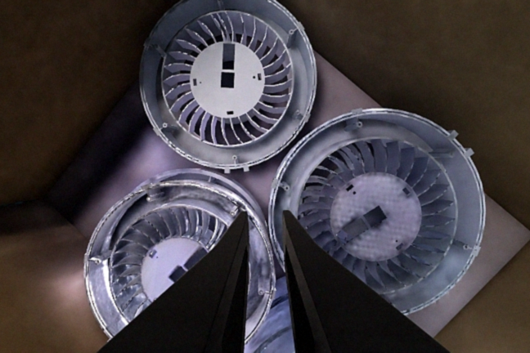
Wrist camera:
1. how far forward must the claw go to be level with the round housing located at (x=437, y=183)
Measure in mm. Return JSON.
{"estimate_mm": 82}
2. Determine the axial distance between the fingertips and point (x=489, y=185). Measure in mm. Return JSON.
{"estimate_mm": 127}
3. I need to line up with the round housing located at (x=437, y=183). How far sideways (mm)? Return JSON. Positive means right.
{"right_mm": 137}
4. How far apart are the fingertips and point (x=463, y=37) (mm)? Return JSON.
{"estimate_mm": 149}
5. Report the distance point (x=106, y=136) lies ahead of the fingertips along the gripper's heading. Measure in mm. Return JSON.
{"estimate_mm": 171}
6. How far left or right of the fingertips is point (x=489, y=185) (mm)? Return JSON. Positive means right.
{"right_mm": 226}
